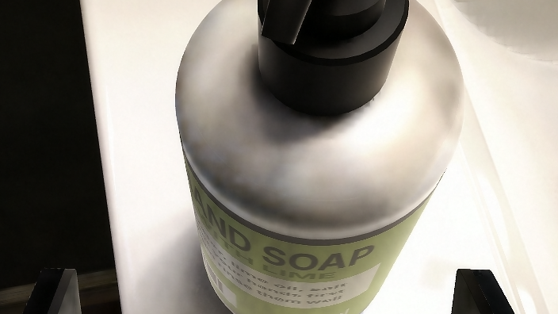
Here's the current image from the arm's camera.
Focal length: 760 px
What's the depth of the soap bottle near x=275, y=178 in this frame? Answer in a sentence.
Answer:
The depth is 15.8 cm.
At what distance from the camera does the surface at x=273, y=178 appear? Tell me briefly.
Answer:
15.8 cm from the camera.
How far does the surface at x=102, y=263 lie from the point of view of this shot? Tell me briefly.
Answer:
107.6 cm.
